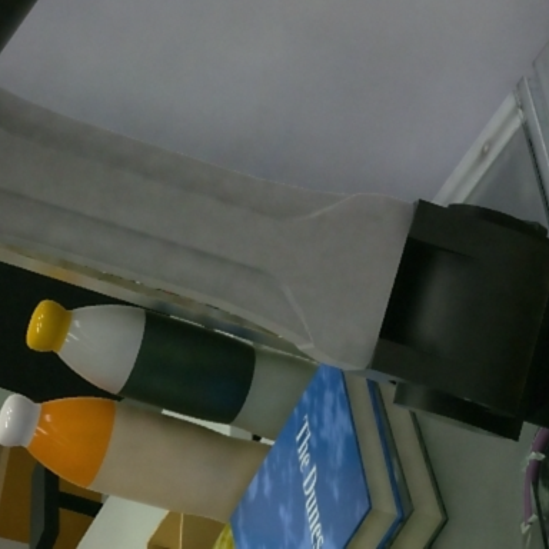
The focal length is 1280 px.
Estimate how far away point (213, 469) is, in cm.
86.5
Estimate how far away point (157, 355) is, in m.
0.850
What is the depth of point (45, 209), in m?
0.450
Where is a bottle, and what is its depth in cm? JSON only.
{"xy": [90, 445], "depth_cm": 83.3}
